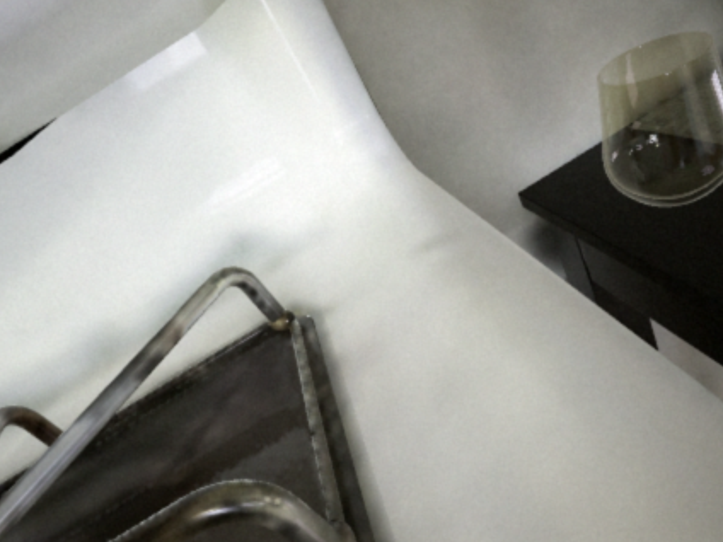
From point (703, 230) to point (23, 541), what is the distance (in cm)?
42.4

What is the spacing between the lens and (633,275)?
0.419m

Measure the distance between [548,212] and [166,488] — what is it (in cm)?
39.5

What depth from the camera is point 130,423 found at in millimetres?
198

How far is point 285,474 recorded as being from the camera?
0.545ft

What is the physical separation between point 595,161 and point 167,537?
19.83 inches

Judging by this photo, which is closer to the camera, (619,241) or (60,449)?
(60,449)

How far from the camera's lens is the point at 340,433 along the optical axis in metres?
0.137

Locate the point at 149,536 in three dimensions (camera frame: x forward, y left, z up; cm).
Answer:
(8.7, 3.6, -4.5)

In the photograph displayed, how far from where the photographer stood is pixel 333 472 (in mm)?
123

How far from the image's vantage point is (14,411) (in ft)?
0.593

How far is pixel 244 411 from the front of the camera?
0.198 m

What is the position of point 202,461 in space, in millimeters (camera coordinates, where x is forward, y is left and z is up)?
(194, 61, -73)

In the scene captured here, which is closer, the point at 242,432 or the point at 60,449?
the point at 60,449

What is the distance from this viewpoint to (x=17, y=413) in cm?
18.2

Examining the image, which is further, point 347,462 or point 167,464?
point 167,464

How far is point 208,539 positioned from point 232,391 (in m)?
0.053
